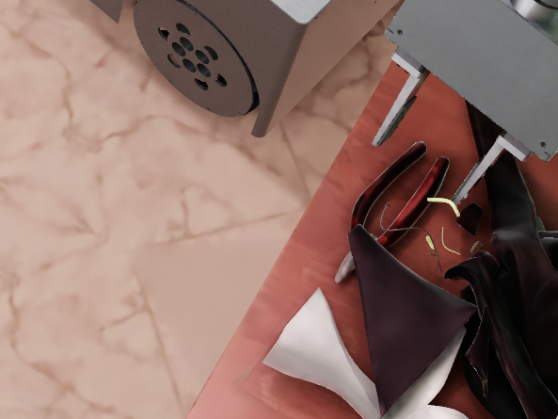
Check: the pliers seen at <370, 198> nearer than 3.3 m to camera? Answer: yep
Check: the dark scrap seen at <398, 314> nearer than 1.1 m to camera? Answer: nope
Check: point <528, 149> nearer than 0.7 m to camera? Answer: nope
